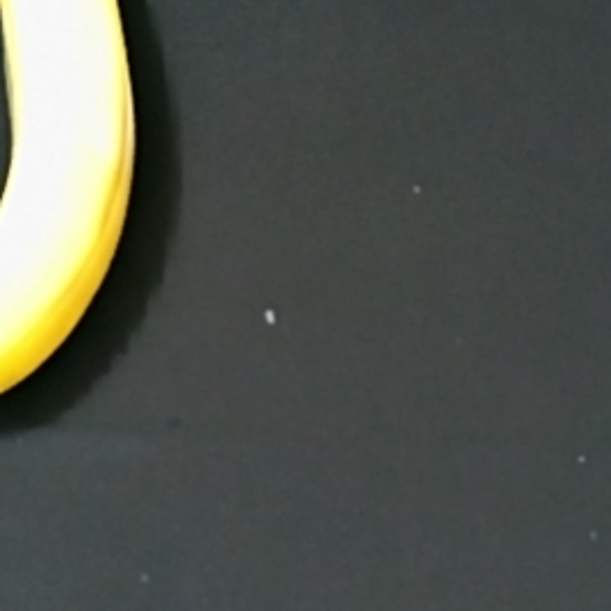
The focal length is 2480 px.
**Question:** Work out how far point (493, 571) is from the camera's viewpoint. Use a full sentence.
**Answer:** Point (493, 571) appears at a camera distance of 68.4 centimeters.

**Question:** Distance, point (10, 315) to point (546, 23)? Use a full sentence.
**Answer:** Taking depth into account, point (10, 315) and point (546, 23) are 19.7 centimeters apart.

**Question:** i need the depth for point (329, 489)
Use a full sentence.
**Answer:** The camera's distance to point (329, 489) comes out to 68.9 centimeters.

